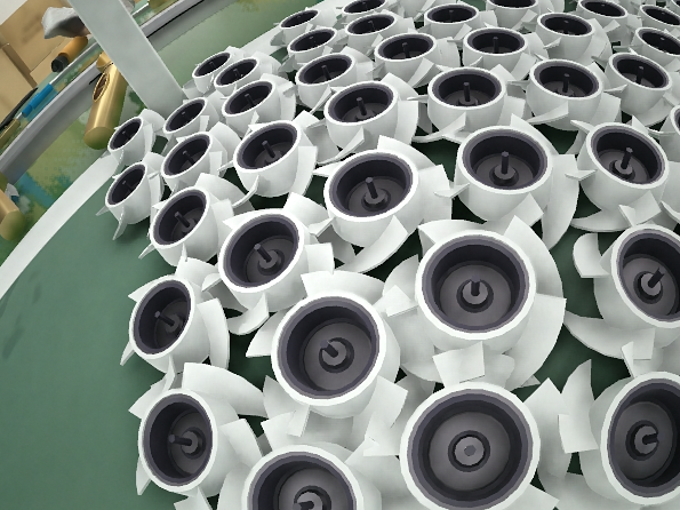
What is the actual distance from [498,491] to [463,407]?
1.9cm

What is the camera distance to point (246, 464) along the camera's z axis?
73 millimetres

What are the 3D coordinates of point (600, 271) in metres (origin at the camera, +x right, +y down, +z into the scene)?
(0.055, 0.003, 0.065)

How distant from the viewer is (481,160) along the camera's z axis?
0.317ft

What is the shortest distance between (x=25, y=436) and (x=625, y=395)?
204mm

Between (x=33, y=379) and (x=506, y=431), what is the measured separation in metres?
0.183

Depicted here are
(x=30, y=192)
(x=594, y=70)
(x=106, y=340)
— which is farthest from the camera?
(x=30, y=192)

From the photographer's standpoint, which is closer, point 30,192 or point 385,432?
point 385,432

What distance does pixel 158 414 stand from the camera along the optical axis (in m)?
0.078

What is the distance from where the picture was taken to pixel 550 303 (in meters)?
0.065

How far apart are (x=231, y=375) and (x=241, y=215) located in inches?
1.88

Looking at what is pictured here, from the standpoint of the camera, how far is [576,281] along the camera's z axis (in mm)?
80

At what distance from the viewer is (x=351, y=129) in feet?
0.363

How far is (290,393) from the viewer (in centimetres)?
7.1

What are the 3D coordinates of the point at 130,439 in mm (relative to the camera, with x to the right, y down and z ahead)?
(-65, 57, 93)

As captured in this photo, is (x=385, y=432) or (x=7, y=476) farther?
(x=7, y=476)

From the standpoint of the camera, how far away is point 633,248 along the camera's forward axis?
0.219 ft
